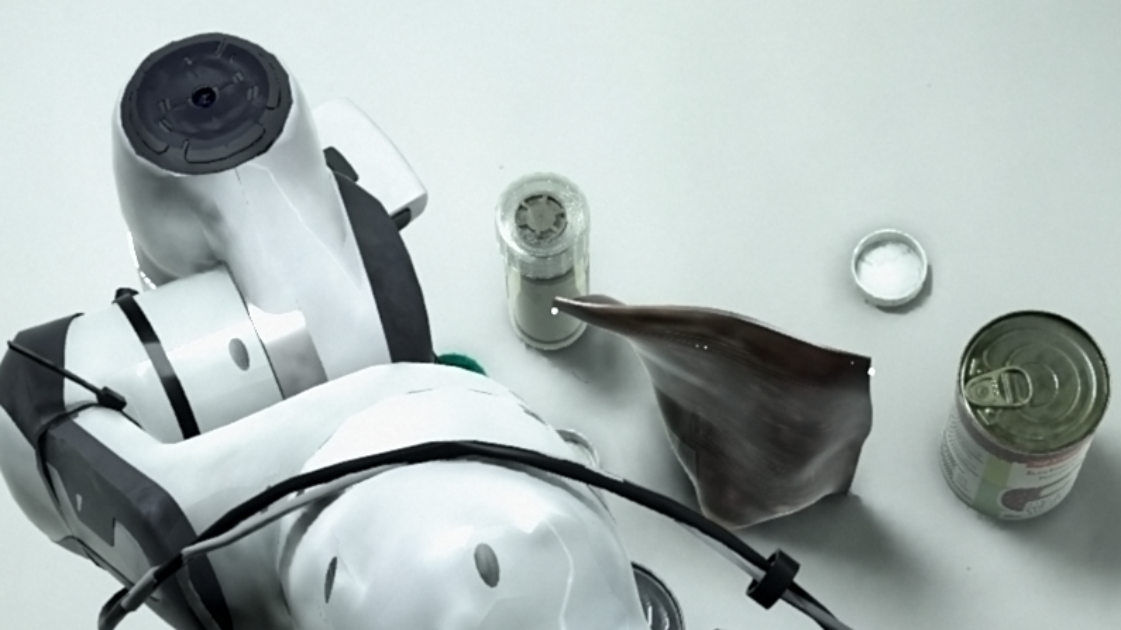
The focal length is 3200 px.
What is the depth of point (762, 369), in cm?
149.2
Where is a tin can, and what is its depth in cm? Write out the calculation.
Position in the image: (1004, 464)
Edge pixels: (954, 383), (1089, 445)
Size in pixels = √((1089 − 954)² + (445 − 383)²) = 149 px
True size ≈ 7.5 cm
Distance = focal length × true size / size in pixels = 3200 × 7.5 / 149 = 161.1 cm
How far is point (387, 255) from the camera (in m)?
1.297
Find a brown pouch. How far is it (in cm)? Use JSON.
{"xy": [750, 444], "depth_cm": 157.3}
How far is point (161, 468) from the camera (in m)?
1.138
